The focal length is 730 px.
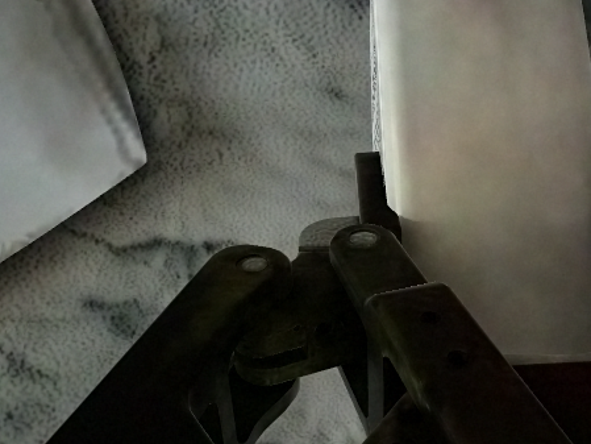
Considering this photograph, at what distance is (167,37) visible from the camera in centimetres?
31.1

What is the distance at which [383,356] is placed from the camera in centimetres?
9.9

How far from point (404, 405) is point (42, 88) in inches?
9.87

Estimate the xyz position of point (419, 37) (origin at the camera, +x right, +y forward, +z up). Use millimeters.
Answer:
(24, 140, 35)

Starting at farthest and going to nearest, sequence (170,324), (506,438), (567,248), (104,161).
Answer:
(104,161), (567,248), (170,324), (506,438)

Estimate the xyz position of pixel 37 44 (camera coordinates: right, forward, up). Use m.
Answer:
(-0.103, 0.302, 0.071)

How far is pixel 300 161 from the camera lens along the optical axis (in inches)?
12.13

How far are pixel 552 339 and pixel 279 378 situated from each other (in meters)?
0.051

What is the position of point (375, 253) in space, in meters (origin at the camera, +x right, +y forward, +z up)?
(0.013, 0.117, -0.005)

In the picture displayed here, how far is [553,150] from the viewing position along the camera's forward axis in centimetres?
13.3

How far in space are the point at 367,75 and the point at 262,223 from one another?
7.6 cm

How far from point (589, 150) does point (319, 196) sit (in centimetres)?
18.0

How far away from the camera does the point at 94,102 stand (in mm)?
304

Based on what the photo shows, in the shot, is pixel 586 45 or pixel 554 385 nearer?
pixel 554 385

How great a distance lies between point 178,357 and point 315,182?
0.702ft

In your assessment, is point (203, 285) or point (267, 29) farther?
point (267, 29)

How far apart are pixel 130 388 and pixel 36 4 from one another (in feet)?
0.824

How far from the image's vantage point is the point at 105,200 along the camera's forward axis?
1.031 ft

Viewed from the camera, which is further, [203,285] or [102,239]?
[102,239]

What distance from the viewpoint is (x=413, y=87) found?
0.137 m

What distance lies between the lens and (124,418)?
0.088 meters

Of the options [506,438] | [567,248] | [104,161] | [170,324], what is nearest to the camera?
[506,438]

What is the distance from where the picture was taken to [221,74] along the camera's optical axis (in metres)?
0.310
